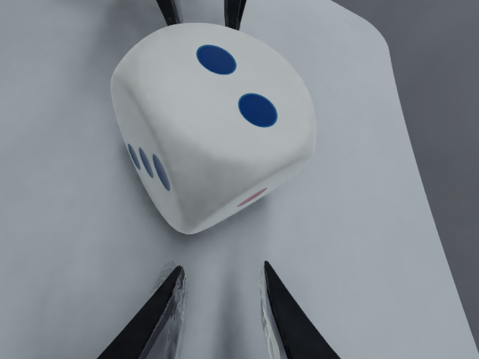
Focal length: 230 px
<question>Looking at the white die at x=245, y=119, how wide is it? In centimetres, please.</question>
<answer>That'd be about 9.8 cm.</answer>
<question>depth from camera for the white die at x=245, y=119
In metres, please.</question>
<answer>I'd say 0.091 m.</answer>
